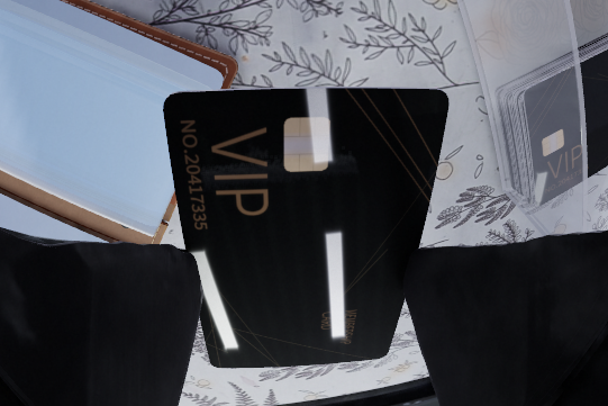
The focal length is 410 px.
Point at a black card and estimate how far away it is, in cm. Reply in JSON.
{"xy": [325, 173], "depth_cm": 8.1}
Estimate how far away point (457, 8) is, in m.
0.139
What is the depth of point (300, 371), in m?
0.231
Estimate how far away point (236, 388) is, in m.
0.236
